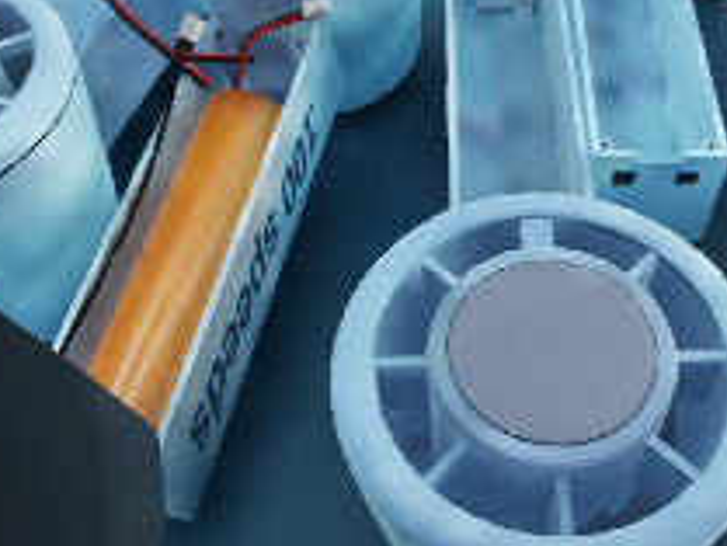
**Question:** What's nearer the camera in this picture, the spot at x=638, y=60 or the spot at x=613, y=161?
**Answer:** The spot at x=613, y=161

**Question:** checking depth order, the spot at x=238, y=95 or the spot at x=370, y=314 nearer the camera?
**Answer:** The spot at x=370, y=314

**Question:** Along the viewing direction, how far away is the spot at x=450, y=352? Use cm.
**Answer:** 12.1 centimeters

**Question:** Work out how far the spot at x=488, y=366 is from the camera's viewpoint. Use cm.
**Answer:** 11.9 centimeters

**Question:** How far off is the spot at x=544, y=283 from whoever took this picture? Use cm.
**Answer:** 12.5 centimeters

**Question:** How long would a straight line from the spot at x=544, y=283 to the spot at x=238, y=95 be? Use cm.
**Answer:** 9.0 centimeters

